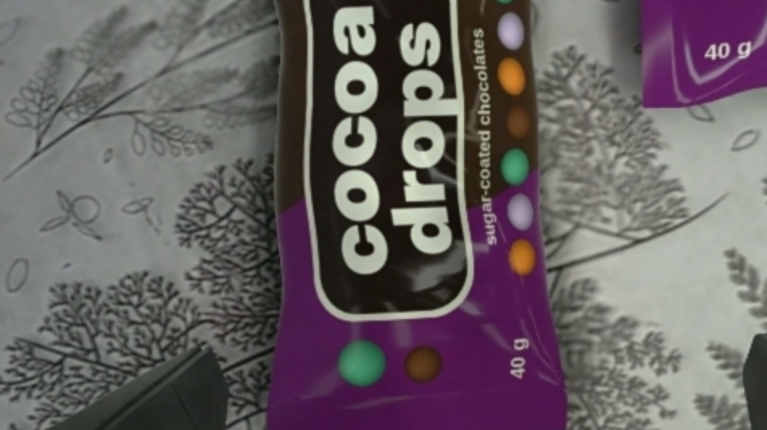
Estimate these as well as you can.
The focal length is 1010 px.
Relative to the end effector, point (393,311) falls on the left.
The distance from the fingertips to the purple candy bag seen at (455,227) is 6.2 centimetres.
Seen from the camera, point (527,342) lies at a depth of 21.3 centimetres.
